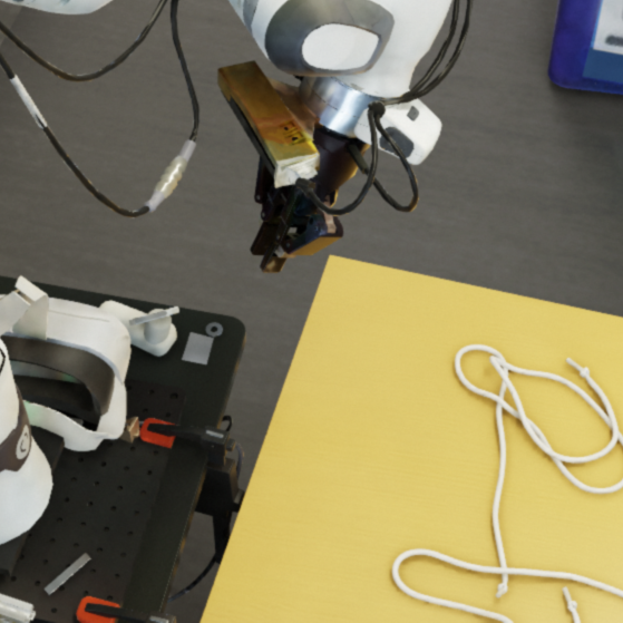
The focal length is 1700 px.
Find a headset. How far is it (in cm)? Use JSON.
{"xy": [48, 371], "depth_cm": 181.6}
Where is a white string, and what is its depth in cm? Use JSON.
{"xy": [525, 571], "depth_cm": 174.0}
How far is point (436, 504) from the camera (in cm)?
181.2
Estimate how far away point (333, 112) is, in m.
1.48
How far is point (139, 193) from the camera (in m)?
3.44
